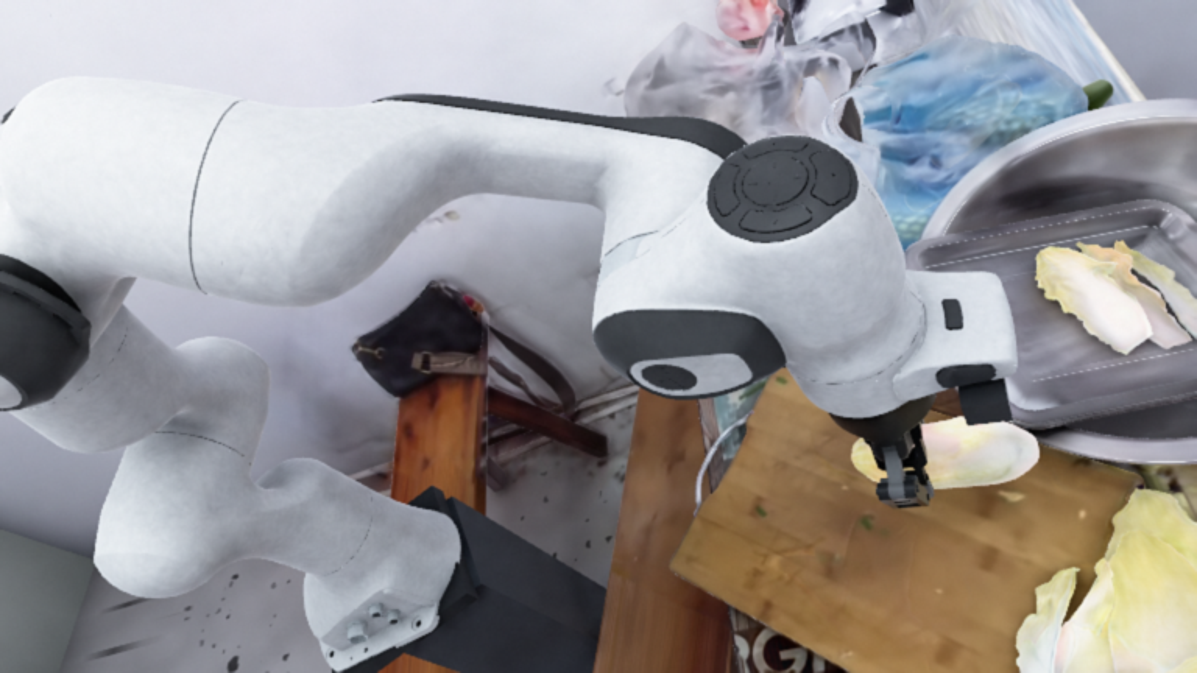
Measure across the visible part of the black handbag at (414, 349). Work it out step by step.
Real size ≈ 27.3 cm
Edge pixels: (374, 381), (477, 300)
Size in pixels = √((477 - 374)² + (381 - 300)²) = 131 px
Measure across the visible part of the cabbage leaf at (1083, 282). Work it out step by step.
Real size ≈ 11.7 cm
Edge pixels: (1043, 249), (1149, 336)
Size in pixels = √((1149 - 1043)² + (336 - 249)²) = 137 px
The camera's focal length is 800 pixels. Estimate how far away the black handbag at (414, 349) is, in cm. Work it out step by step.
Depth = focal length × real size / size in pixels = 800 × 27.3 / 131 = 166.7 cm
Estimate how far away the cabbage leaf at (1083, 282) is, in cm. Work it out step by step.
Depth = focal length × real size / size in pixels = 800 × 11.7 / 137 = 68.3 cm
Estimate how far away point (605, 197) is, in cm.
51.7
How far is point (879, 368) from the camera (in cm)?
44.9
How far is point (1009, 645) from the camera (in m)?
0.648
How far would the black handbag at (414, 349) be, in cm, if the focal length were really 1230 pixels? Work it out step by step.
Depth = focal length × real size / size in pixels = 1230 × 27.3 / 131 = 256.3 cm
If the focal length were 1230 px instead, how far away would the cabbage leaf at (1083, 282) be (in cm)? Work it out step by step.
Depth = focal length × real size / size in pixels = 1230 × 11.7 / 137 = 105.0 cm
